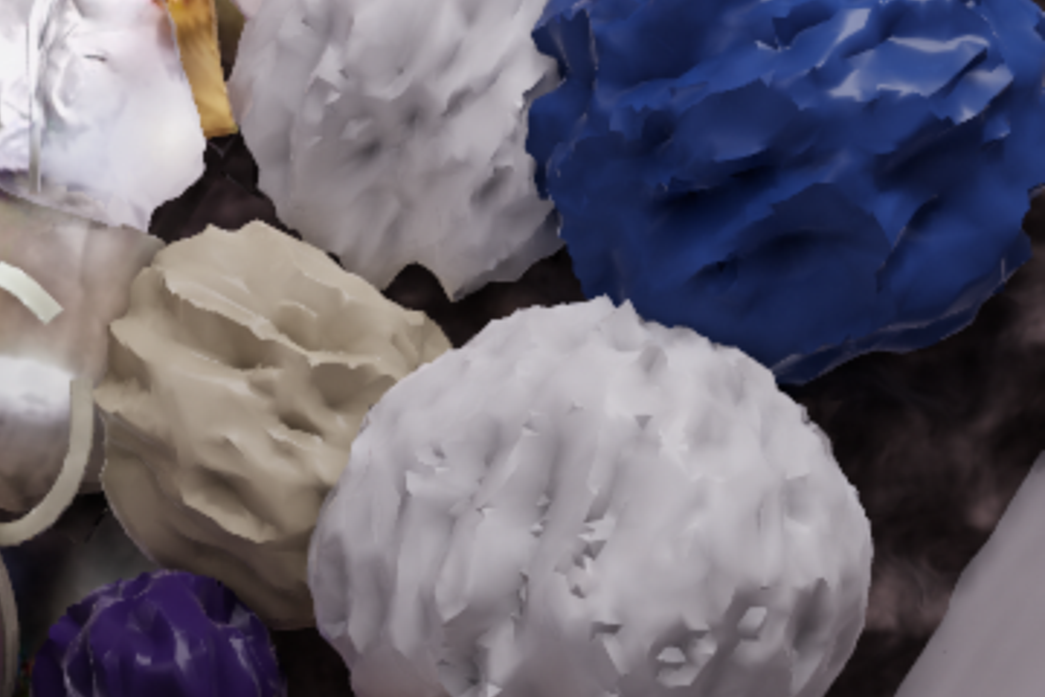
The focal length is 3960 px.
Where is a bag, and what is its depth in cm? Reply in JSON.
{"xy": [428, 114], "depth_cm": 243.7}
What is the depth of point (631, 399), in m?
2.242
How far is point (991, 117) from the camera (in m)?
2.323
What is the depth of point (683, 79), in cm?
233.6
